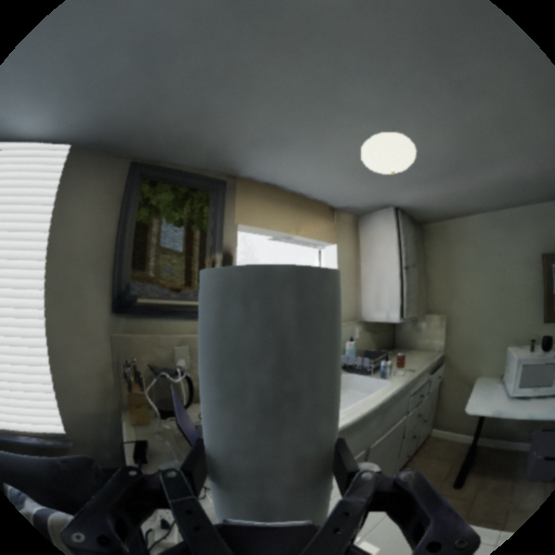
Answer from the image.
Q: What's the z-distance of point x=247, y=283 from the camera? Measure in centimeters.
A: 9.9 cm
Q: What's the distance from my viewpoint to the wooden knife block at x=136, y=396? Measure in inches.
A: 30.2 in
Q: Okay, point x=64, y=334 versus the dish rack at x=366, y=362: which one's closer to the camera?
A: point x=64, y=334
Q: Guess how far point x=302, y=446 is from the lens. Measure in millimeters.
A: 94 mm
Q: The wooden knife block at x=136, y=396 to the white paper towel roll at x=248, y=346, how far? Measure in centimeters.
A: 98.0 cm
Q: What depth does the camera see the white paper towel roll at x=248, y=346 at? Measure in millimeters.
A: 96 mm
